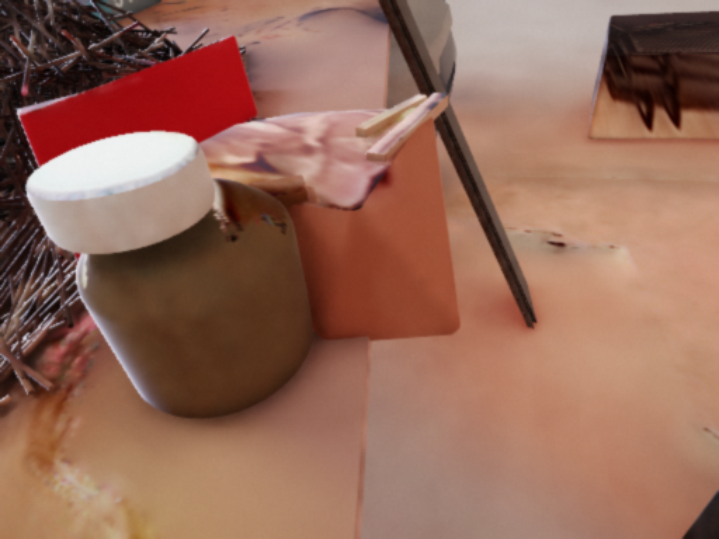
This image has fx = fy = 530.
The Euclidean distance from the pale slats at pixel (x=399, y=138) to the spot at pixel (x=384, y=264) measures 9.7 cm.
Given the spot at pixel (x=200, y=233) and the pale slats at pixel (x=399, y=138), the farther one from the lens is the pale slats at pixel (x=399, y=138).
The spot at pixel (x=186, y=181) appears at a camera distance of 19.1 cm.
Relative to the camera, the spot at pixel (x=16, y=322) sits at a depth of 28.9 cm.
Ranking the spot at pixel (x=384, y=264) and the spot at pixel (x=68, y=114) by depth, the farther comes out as the spot at pixel (x=68, y=114).
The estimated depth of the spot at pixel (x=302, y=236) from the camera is 25.6 cm.
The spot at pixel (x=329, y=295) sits 25.8 cm from the camera.
